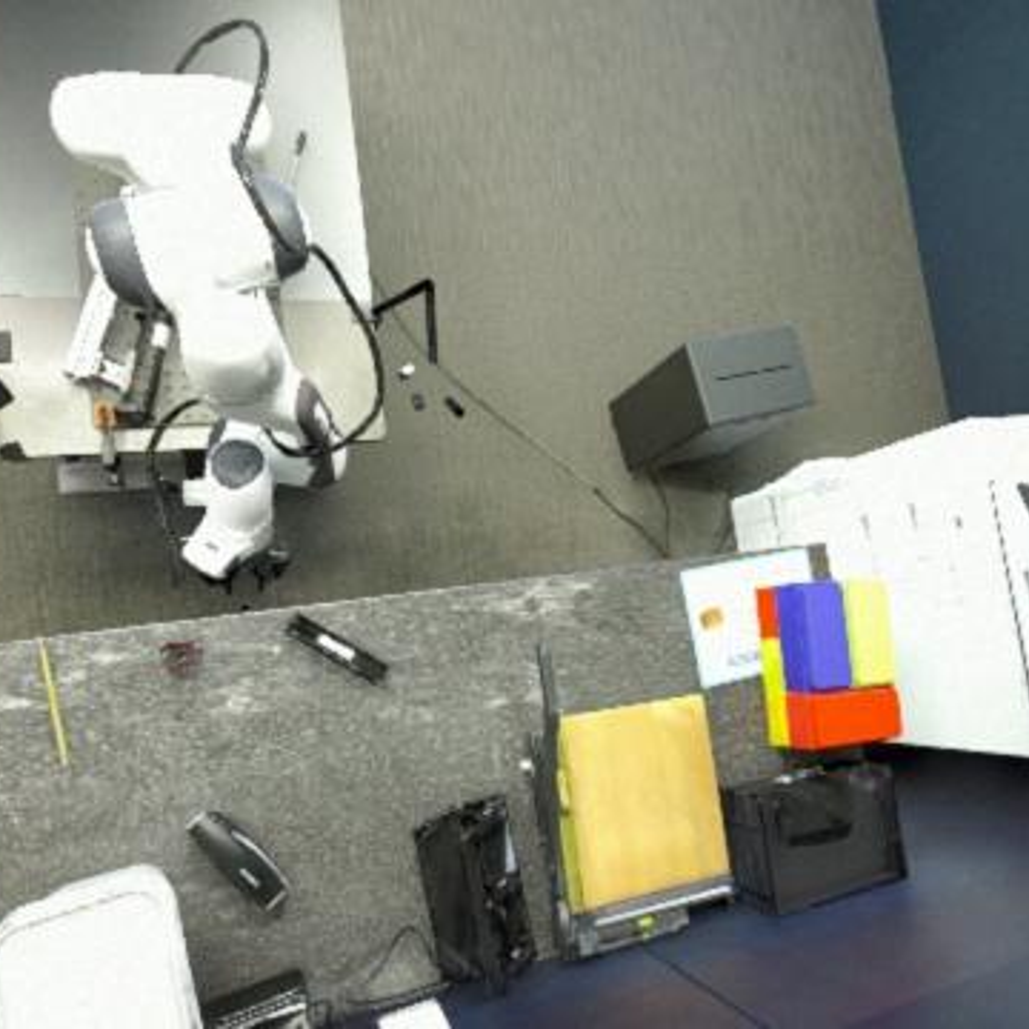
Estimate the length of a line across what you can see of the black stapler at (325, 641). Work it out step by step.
Actual span ≈ 16.1 cm
Edges: (291, 622), (383, 675)
Span in pixels = √((383 − 291)² + (675 − 622)²) = 106 px
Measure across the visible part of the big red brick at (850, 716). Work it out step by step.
Actual span ≈ 20.6 cm
Edges: (786, 722), (899, 712)
Span in pixels = √((899 − 786)² + (722 − 712)²) = 113 px
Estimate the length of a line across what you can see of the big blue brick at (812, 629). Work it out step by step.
Actual span ≈ 18.7 cm
Edges: (807, 583), (819, 691)
Span in pixels = √((819 − 807)² + (691 − 583)²) = 109 px
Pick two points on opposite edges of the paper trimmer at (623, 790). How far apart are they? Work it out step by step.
Actual span ≈ 32.1 cm
Edges: (534, 807), (714, 773)
Span in pixels = √((714 − 534)² + (807 − 773)²) = 183 px
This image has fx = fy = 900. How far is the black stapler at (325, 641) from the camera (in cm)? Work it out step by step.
Depth = focal length × actual span ÷ span in pixels = 900 × 16.1 ÷ 106 = 136.7 cm
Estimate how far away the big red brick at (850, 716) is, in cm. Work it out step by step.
Depth = focal length × actual span ÷ span in pixels = 900 × 20.6 ÷ 113 = 164.1 cm
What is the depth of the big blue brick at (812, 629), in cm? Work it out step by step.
Depth = focal length × actual span ÷ span in pixels = 900 × 18.7 ÷ 109 = 154.4 cm
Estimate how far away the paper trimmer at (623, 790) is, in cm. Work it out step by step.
Depth = focal length × actual span ÷ span in pixels = 900 × 32.1 ÷ 183 = 157.9 cm
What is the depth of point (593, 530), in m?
2.56
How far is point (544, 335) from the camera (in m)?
2.60
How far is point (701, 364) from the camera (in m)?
2.16
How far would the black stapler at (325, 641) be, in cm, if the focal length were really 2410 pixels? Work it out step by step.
Depth = focal length × actual span ÷ span in pixels = 2410 × 16.1 ÷ 106 = 366.0 cm
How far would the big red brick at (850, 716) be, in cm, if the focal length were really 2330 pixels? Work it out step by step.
Depth = focal length × actual span ÷ span in pixels = 2330 × 20.6 ÷ 113 = 424.8 cm
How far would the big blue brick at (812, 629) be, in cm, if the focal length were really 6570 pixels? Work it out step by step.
Depth = focal length × actual span ÷ span in pixels = 6570 × 18.7 ÷ 109 = 1127.1 cm
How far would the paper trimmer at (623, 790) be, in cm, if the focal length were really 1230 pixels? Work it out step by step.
Depth = focal length × actual span ÷ span in pixels = 1230 × 32.1 ÷ 183 = 215.8 cm
